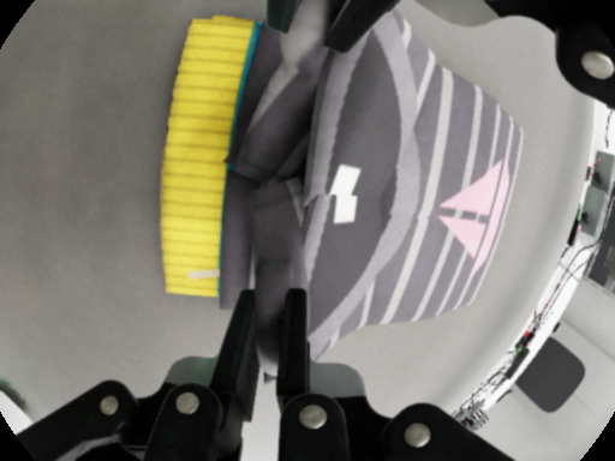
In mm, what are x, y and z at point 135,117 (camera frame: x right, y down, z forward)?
(-95, -62, 102)

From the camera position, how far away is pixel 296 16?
0.039 m

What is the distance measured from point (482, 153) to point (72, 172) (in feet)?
0.812

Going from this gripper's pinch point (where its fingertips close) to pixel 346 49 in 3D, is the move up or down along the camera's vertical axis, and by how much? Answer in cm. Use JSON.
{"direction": "up", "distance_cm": 6.8}

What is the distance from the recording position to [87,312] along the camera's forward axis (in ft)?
0.426

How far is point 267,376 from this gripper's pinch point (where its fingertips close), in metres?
0.036

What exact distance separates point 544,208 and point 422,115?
1.013ft

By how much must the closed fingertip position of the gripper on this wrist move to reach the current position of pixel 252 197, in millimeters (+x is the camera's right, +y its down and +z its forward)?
(-8, -38, 2)

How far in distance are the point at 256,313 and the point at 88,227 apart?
0.445 ft

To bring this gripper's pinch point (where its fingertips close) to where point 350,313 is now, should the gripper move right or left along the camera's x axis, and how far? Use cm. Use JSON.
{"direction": "right", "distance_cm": 3.3}

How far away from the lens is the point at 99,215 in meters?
0.113

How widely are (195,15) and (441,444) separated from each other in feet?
0.619

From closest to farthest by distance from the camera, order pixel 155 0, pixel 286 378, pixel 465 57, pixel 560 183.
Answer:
pixel 286 378, pixel 155 0, pixel 465 57, pixel 560 183

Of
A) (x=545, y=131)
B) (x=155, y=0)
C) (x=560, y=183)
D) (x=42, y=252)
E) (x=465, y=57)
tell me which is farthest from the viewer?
(x=560, y=183)

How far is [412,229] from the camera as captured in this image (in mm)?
123

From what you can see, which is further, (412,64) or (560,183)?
(560,183)

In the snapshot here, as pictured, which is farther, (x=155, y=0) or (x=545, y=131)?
(x=545, y=131)

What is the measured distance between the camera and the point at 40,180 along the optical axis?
0.091 meters

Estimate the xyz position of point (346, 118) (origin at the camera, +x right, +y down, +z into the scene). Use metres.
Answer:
(0.013, -0.037, 0.075)

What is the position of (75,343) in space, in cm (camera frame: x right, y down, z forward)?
(-21.1, 10.3, 13.4)

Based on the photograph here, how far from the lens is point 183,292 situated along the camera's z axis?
12.8cm

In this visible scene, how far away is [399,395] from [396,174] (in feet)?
1.059

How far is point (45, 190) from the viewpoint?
9.4cm

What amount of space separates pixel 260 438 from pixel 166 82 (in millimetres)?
386

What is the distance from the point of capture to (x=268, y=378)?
9.1 cm

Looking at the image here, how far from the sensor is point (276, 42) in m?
0.086

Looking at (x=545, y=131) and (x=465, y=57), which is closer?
(x=465, y=57)
